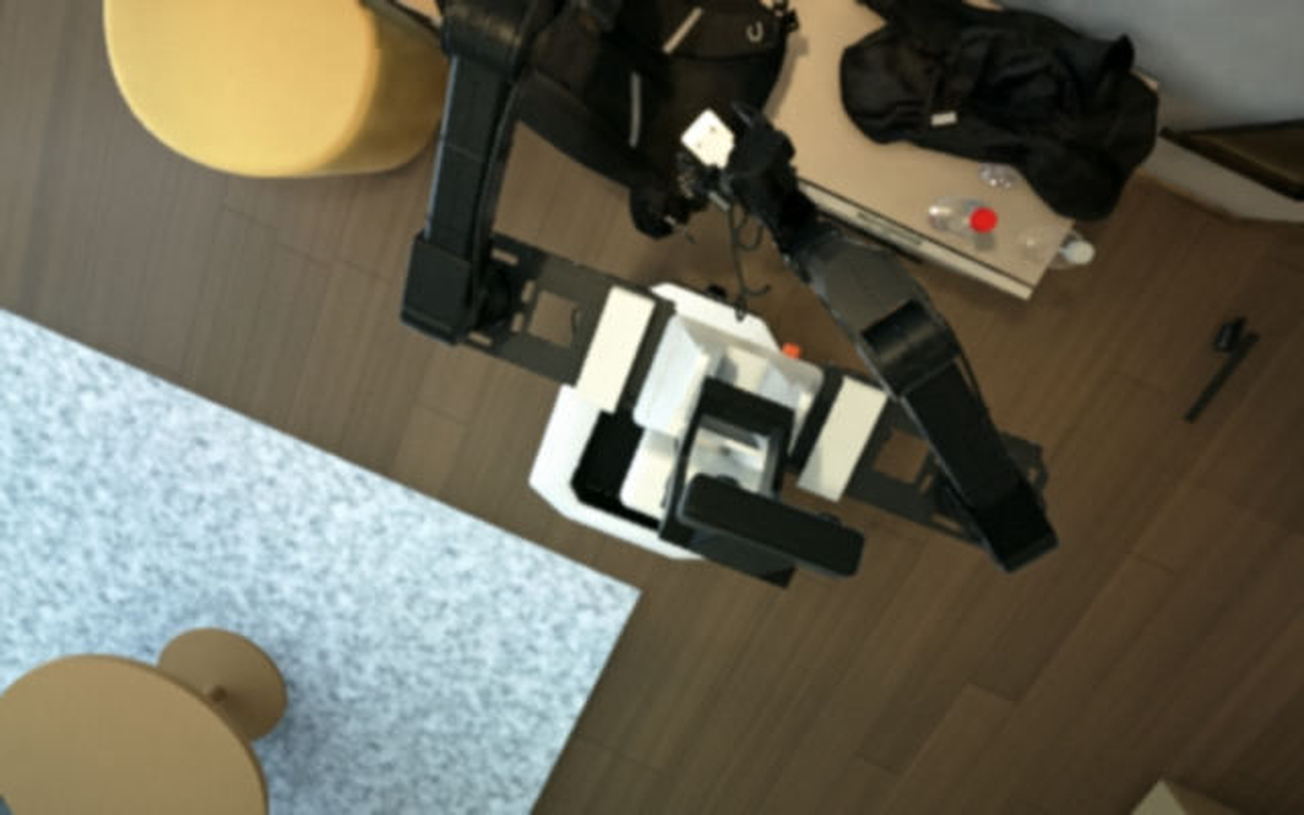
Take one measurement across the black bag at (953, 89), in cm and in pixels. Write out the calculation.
Actual size ≈ 46.7 cm
Opposite edges: (839, 61), (1155, 141)
Size in the image = sqrt((1155 - 839)^2 + (141 - 61)^2) = 326 px
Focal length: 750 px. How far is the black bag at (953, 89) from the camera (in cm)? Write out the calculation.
Distance from the camera = focal length * actual size / size in the image = 750 * 46.7 / 326 = 107.4 cm
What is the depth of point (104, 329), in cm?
213.5
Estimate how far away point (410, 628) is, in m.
2.32
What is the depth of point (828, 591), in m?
2.16
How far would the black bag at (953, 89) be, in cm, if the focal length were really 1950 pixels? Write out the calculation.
Distance from the camera = focal length * actual size / size in the image = 1950 * 46.7 / 326 = 279.3 cm
